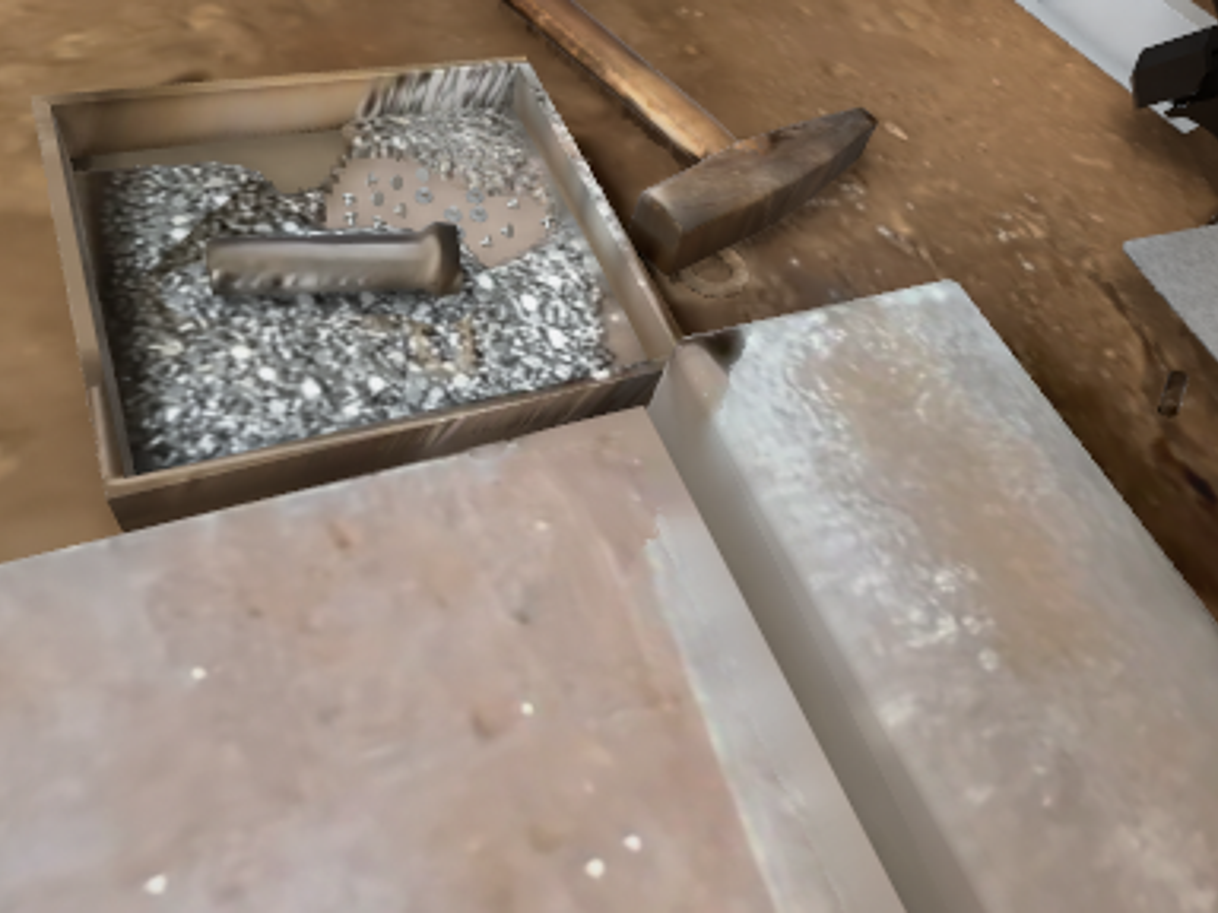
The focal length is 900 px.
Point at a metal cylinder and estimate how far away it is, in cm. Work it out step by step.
Location: (372, 258)
Endpoints: (206, 259), (459, 259)
Apparent size = 459 - 206 = 253 px
Real size ~ 8.0 cm
Distance from the camera = focal length * real size / apparent size = 900 * 8.0 / 253 = 28.5 cm
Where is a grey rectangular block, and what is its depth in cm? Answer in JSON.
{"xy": [978, 638], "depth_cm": 24.0}
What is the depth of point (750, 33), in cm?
46.4
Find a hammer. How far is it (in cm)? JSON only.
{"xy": [759, 194], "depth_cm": 35.4}
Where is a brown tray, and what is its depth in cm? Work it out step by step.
Location: (157, 122)
Endpoints: (73, 315), (615, 214)
Apparent size = sqrt((615 - 73)**2 + (315 - 214)**2) = 551 px
Real size ~ 18.2 cm
Distance from the camera = focal length * real size / apparent size = 900 * 18.2 / 551 = 29.7 cm
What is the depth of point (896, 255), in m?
0.39
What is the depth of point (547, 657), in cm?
24.8
